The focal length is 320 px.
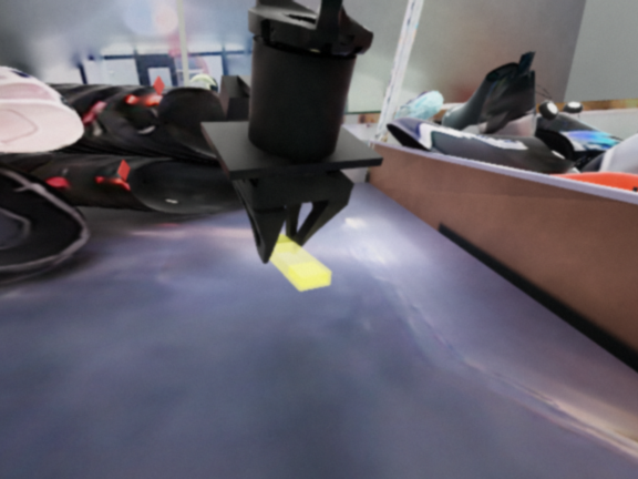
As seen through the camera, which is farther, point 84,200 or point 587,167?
point 587,167

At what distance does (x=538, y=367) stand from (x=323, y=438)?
14.1 centimetres

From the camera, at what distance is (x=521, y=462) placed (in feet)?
0.494

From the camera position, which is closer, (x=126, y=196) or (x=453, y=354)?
(x=453, y=354)

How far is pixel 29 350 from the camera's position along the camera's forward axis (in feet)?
0.737

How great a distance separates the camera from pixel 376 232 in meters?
0.437

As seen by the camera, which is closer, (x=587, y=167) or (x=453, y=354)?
(x=453, y=354)

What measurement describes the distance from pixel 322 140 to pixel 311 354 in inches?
5.50

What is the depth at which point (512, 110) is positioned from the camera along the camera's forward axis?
1.620 feet

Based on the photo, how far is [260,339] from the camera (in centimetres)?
23.3

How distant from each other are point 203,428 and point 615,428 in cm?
20.8

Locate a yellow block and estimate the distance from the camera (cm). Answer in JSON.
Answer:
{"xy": [296, 261], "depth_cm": 22.9}

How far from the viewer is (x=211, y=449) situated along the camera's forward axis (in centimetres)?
15.6

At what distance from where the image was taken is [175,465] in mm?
148

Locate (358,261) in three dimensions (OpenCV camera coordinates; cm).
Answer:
(4.2, 2.4, 35.4)

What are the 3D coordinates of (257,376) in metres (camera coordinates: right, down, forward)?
(-0.040, 0.086, 0.200)

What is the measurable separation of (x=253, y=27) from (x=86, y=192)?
48.6 cm

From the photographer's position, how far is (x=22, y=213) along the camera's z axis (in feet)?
1.278
